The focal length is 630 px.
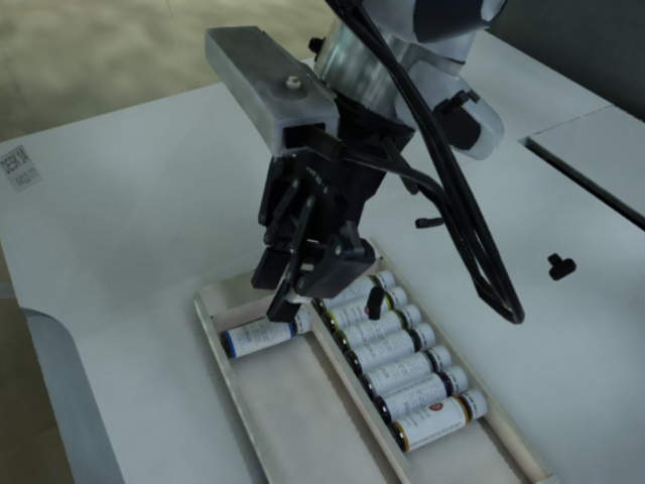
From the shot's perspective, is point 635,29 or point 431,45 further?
point 635,29

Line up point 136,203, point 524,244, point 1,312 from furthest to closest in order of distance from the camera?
1. point 1,312
2. point 136,203
3. point 524,244

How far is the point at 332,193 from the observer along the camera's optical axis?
425 millimetres

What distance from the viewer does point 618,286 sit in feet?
1.986

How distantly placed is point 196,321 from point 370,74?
306 mm

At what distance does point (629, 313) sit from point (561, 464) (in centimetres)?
18.1

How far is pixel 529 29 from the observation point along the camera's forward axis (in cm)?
97.5

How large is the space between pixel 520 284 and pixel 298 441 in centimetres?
26.7

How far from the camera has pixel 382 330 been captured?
1.770 feet

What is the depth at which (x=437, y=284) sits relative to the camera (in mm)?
611

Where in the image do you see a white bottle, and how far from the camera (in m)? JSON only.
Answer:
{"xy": [395, 369], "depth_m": 0.506}

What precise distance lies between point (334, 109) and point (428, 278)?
0.319 m

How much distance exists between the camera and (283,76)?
36.0 centimetres

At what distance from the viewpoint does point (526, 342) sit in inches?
21.98

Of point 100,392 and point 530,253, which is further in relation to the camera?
point 530,253

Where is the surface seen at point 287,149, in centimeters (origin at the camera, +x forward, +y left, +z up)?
(33.2, 1.8, 4.8)

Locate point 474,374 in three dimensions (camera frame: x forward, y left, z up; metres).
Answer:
(0.501, -0.121, -0.105)

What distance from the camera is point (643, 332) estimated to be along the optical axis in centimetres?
56.5
